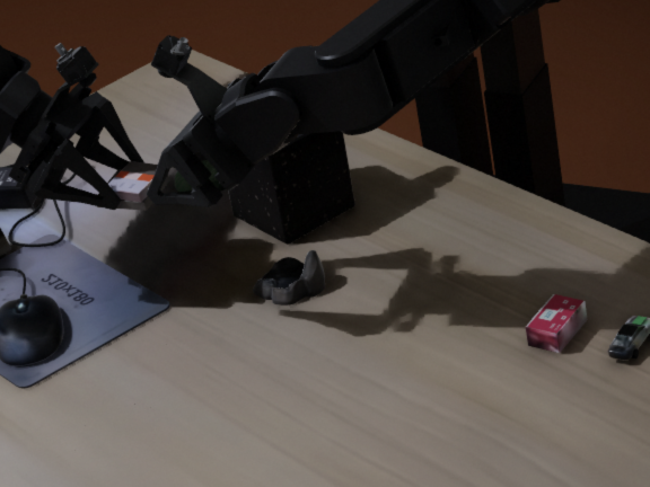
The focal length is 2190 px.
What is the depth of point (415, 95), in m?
1.916
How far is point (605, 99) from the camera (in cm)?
376.1
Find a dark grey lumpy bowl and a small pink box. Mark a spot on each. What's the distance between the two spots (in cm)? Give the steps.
Dark grey lumpy bowl: at (289, 280), depth ≈ 210.1 cm
Small pink box: at (567, 322), depth ≈ 193.0 cm
Difference in the image plane ≈ 24.2 cm
Depth difference = 210.1 - 193.0 = 17.1 cm
Straight-line distance = √(difference in the image plane² + depth difference²) = √(24.2² + 17.1²) = 29.6 cm
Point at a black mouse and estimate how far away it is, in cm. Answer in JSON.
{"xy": [32, 322], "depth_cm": 206.6}
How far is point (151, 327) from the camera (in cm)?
208.2
